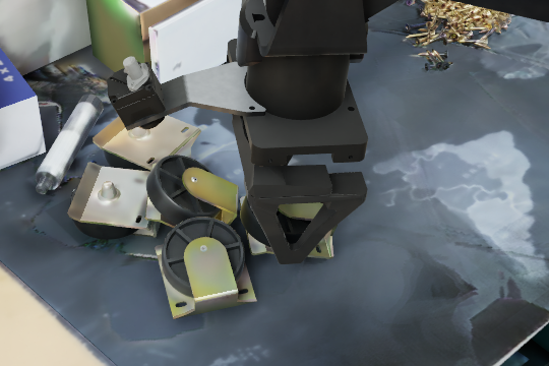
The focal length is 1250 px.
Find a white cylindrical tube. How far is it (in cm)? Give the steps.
Position in the image: (58, 164)
Opposite edges: (49, 150), (72, 163)
Apparent size = √((72 - 49)² + (163 - 150)²) = 26 px
True size ≈ 1.7 cm
Distance from the camera = focal length × true size / apparent size = 1250 × 1.7 / 26 = 81.7 cm
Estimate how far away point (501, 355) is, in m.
0.722
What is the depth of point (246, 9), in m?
0.681
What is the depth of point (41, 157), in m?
0.849
